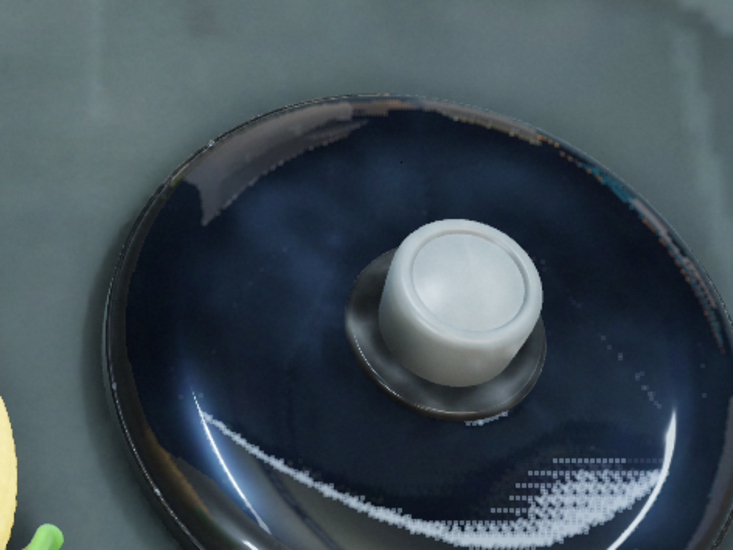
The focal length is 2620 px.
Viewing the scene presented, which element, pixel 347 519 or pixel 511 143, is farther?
pixel 511 143

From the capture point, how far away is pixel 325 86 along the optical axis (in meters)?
0.485

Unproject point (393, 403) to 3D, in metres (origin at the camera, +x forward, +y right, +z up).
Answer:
(0.432, 0.004, -0.021)

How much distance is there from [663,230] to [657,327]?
0.023 m

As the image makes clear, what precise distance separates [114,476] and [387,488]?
0.149 feet

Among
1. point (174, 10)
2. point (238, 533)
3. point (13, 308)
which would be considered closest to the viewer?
point (238, 533)

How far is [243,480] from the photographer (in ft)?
1.373

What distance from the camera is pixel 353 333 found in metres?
0.435

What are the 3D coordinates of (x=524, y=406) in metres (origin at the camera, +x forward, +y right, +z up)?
(0.438, 0.026, -0.022)

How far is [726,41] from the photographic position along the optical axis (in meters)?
0.514

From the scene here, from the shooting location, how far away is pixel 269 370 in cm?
43.0

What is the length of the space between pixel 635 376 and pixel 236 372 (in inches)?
2.73

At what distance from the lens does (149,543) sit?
1.391 feet

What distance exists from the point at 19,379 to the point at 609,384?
0.325 ft

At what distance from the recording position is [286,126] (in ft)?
1.521

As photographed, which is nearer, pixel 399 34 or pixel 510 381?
pixel 510 381

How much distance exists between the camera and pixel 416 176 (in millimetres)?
460

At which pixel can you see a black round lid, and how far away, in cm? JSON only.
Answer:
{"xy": [378, 415], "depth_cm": 43.0}
